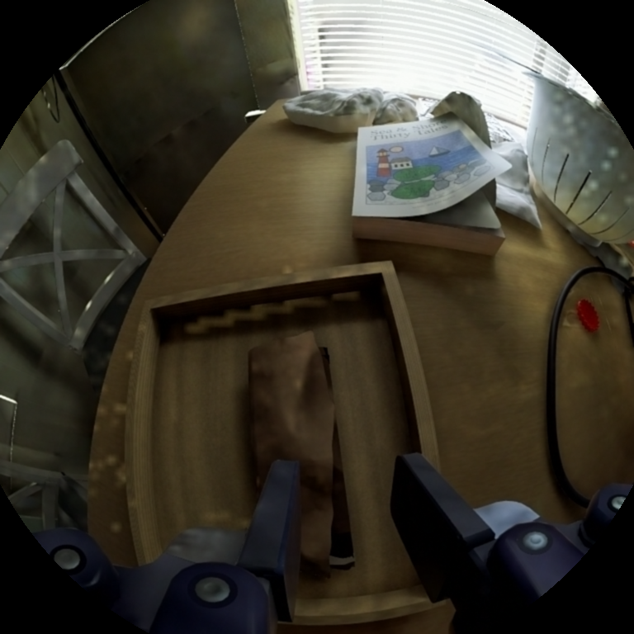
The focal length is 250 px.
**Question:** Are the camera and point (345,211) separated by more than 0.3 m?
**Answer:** No

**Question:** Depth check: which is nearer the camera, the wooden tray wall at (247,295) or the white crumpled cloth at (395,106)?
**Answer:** The wooden tray wall

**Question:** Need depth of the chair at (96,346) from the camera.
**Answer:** 0.454 m

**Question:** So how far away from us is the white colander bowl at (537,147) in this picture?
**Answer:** 0.148 m

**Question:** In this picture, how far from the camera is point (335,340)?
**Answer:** 0.139 m

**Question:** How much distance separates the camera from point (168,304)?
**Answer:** 0.143 m

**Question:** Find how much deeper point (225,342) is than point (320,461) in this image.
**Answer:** 0.054 m

